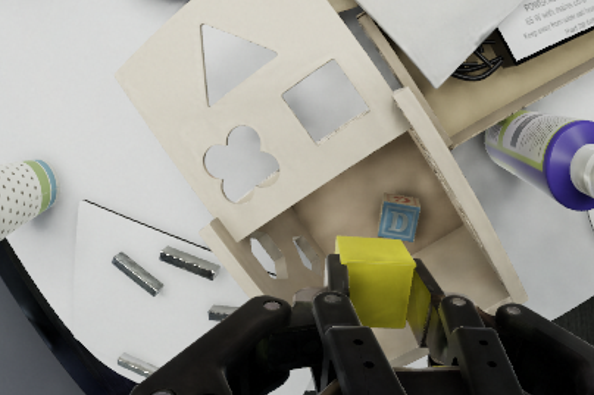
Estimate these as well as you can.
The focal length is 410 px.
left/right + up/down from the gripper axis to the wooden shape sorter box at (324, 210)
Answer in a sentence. It's 0.013 m left and 0.026 m down in the gripper's frame.
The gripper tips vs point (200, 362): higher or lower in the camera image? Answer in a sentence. The gripper tips are higher in the camera image.
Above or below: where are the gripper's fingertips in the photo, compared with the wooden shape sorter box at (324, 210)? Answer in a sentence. The gripper's fingertips appear below the wooden shape sorter box at (324, 210) in the photo.
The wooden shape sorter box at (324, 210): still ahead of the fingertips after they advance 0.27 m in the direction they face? No
